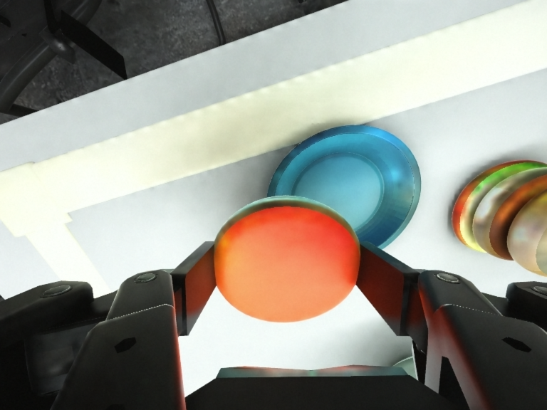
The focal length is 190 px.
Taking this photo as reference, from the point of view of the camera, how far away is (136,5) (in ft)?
2.36

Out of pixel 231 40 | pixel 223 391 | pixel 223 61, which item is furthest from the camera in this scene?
pixel 231 40

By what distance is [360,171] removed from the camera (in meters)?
0.13

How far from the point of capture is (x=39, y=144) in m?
0.13

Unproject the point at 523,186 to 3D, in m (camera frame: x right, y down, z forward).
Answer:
(0.149, -0.011, 0.114)

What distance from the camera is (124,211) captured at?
14.1 cm

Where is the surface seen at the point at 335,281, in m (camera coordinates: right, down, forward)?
(0.029, 0.036, 0.091)

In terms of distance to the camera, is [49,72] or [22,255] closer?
[22,255]

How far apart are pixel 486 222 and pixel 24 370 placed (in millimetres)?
212

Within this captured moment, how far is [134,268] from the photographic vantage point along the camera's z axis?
0.16m

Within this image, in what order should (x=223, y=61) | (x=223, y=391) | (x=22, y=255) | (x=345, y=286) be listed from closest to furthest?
(x=223, y=391) → (x=345, y=286) → (x=223, y=61) → (x=22, y=255)

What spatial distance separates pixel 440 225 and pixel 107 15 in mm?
1206

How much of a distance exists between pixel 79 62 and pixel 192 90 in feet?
3.63

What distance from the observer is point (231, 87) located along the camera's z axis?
0.384 feet

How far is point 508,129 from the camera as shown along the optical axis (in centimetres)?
12.6

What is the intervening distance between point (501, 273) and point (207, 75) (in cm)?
27.4

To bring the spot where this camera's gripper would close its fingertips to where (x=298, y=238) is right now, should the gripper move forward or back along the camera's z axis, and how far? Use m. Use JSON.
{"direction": "back", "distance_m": 0.020}

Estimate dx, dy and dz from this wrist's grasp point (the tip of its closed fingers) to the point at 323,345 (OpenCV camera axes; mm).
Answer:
(42, 110, 82)

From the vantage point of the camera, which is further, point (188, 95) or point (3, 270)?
point (3, 270)

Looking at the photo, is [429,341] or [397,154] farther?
[397,154]

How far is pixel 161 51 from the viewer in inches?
30.08

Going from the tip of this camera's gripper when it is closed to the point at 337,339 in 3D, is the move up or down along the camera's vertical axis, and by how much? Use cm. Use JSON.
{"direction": "down", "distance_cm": 10.2}

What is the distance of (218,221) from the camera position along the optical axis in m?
0.14

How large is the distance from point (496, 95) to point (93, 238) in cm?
29.6

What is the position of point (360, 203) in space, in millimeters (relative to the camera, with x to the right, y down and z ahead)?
(63, -1, 137)

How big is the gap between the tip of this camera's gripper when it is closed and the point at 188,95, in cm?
11.3

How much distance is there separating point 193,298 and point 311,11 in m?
1.03
